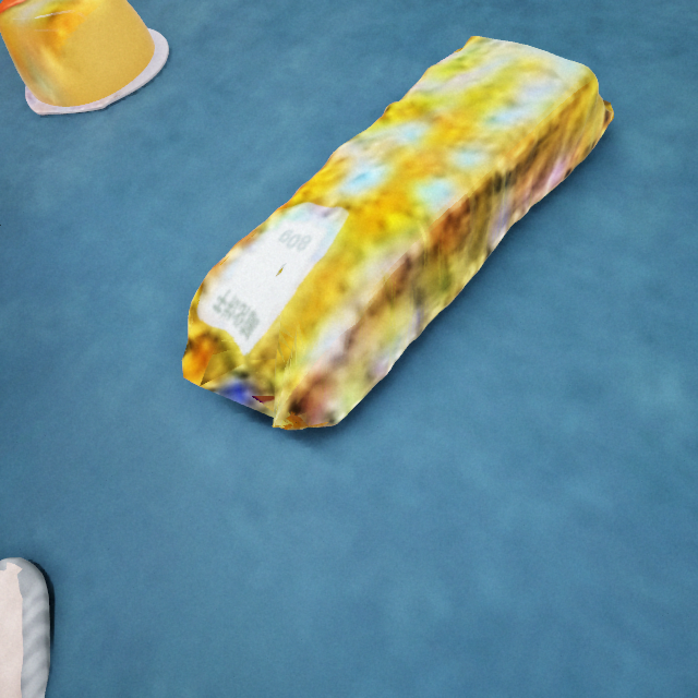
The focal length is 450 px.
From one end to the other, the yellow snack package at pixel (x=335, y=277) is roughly 15.6 cm.
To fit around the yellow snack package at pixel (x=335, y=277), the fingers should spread 6.1 cm.
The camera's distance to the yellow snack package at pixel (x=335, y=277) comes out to 13.2 cm.
